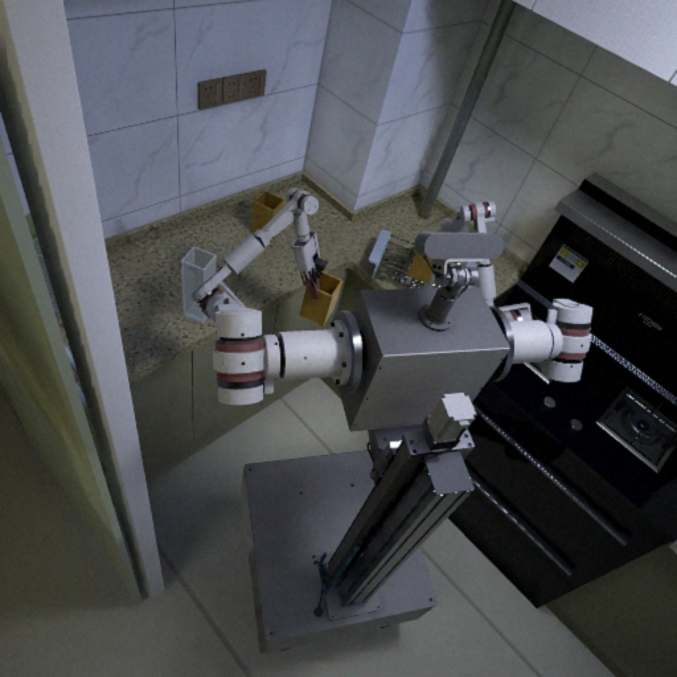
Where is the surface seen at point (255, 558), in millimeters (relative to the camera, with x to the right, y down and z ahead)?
(-261, 696, 1670)

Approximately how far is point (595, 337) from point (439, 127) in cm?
103.0

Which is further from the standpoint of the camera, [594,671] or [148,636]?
[594,671]

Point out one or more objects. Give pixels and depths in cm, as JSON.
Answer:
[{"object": "tan wooden box", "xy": [331, 284], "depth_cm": 166.6}, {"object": "dish rack", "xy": [373, 258], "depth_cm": 189.6}, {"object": "brown wall sockets", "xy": [237, 83], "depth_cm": 170.0}, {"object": "grey pipe", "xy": [481, 69], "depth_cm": 178.0}]

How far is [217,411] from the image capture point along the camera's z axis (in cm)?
209.9

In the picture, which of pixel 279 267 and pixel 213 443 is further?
pixel 213 443

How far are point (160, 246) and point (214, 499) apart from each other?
1032 millimetres

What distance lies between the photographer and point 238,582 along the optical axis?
77.73 inches

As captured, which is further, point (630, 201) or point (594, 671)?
point (594, 671)

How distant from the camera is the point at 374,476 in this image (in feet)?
3.877

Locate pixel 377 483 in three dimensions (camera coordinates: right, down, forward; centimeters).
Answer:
(8.7, 32.3, 118.0)

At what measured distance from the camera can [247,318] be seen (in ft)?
3.115

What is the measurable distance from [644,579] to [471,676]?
0.719 meters

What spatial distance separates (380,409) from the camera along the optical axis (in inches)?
43.32

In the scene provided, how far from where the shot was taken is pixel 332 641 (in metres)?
1.912

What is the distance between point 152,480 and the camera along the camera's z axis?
2146mm

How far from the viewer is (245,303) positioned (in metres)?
1.747

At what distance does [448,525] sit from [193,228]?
161.7 cm
